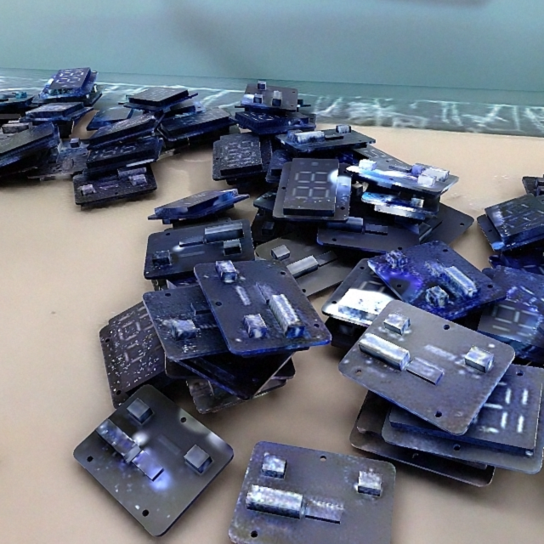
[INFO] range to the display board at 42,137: 32.8 cm.
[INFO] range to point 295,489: 17.1 cm.
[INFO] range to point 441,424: 16.2 cm.
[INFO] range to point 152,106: 35.7 cm.
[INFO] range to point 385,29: 55.6 cm.
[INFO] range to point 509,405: 16.6 cm.
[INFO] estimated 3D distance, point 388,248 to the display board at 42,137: 20.6 cm.
